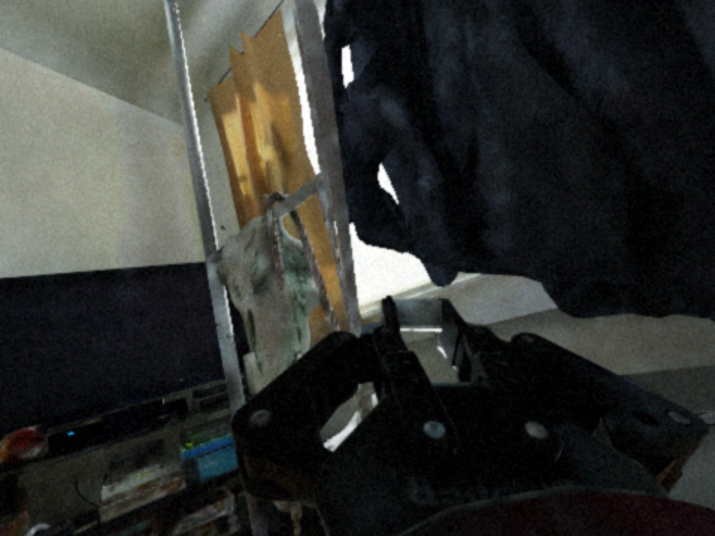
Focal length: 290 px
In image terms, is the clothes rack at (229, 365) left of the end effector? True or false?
true

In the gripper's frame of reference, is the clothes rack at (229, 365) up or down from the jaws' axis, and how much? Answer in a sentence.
From the hand camera's perspective, the clothes rack at (229, 365) is offset from the gripper centerline by 229mm down.

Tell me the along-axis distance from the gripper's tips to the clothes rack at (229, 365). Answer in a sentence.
Depth-wise, along the approach, the clothes rack at (229, 365) lies in front of the fingers by 270mm.

